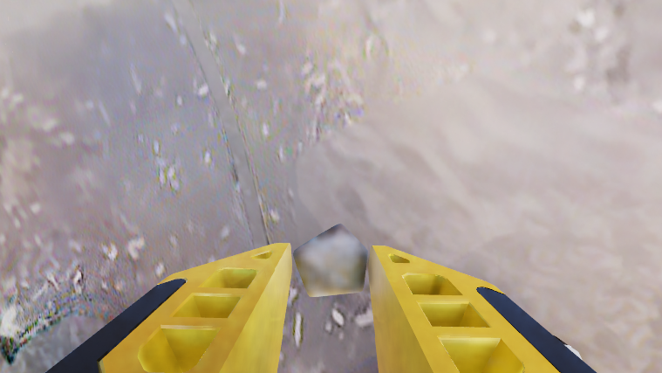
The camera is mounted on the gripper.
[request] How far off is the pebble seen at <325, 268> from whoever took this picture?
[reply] Somewhere near 3.8 inches.
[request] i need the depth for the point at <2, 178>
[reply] I'd say 8.7 inches.
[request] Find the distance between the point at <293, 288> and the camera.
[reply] I'd estimate 7.5 inches.
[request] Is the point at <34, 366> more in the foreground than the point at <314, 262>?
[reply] No
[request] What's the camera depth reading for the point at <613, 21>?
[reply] 5.9 inches, roughly.
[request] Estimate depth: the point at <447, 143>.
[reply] Approximately 6.8 inches.
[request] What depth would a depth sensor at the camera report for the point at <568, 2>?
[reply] Approximately 6.1 inches.
